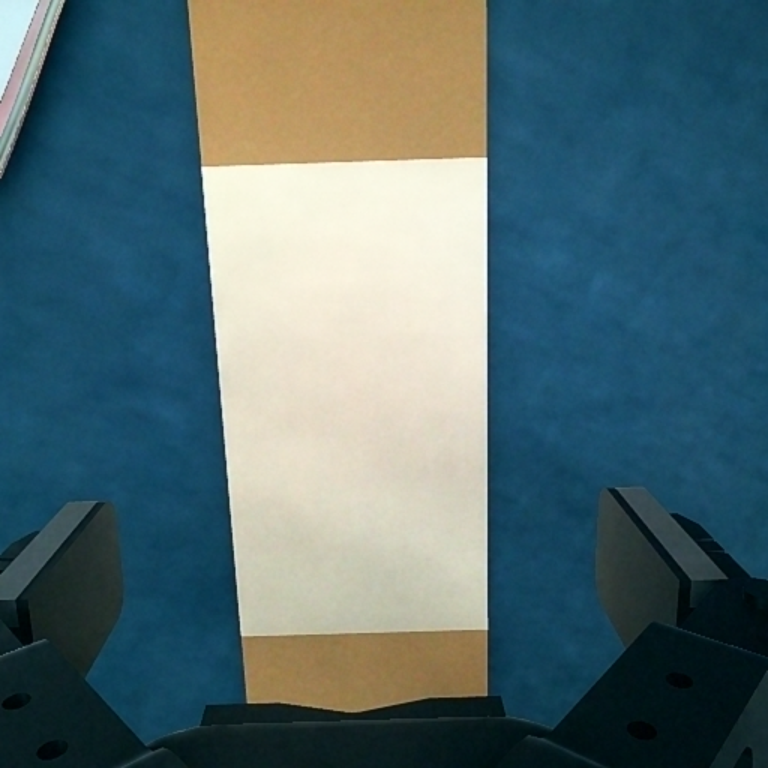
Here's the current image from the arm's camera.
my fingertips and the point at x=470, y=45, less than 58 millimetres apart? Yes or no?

No.

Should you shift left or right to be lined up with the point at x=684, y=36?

Right.

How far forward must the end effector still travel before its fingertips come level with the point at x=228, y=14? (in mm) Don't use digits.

Sixty-four millimetres.

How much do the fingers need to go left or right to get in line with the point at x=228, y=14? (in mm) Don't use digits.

Thirty millimetres left.

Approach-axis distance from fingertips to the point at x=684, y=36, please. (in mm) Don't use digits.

Sixty-three millimetres.

